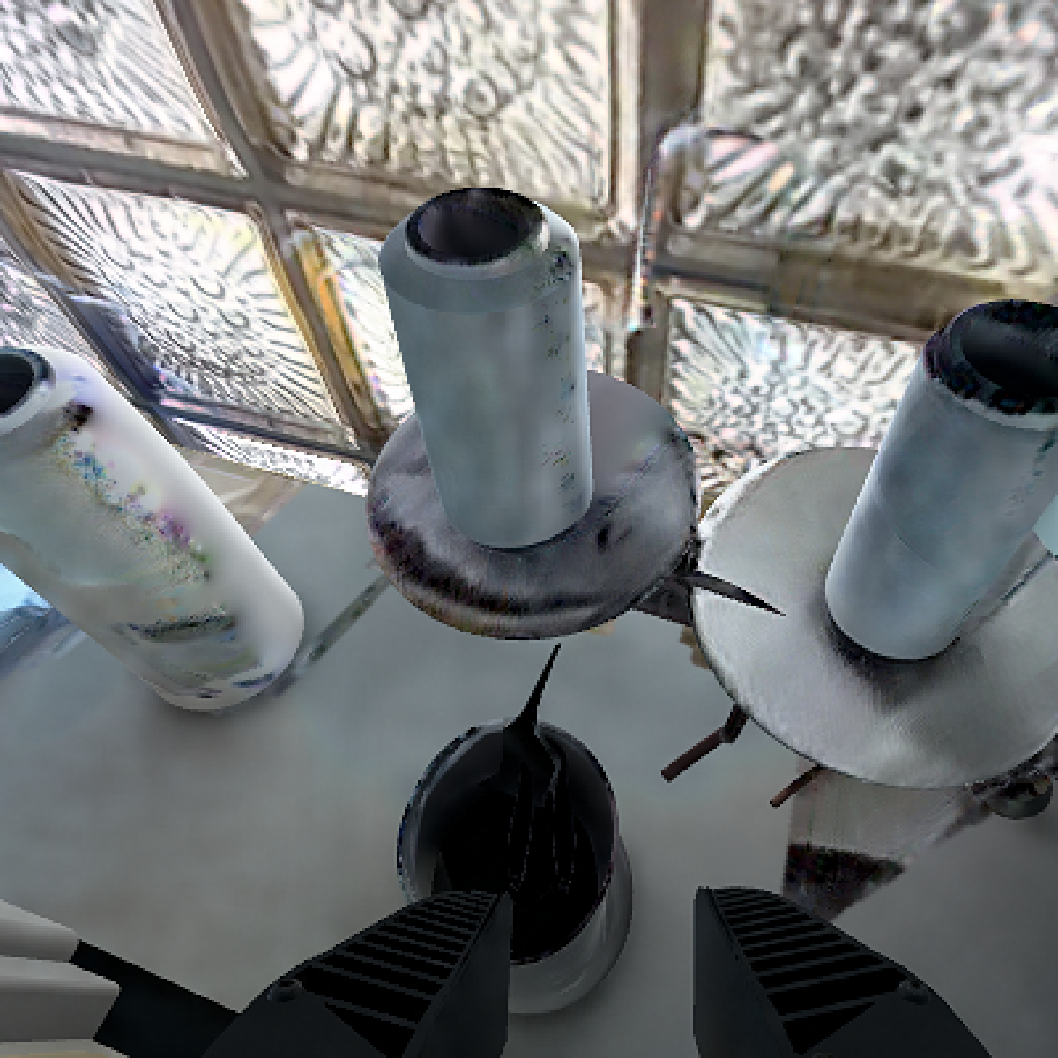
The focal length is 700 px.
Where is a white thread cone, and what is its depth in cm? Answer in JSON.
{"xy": [929, 517], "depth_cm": 15.6}
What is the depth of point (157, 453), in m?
0.246
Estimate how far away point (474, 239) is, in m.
0.185
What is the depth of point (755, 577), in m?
0.234
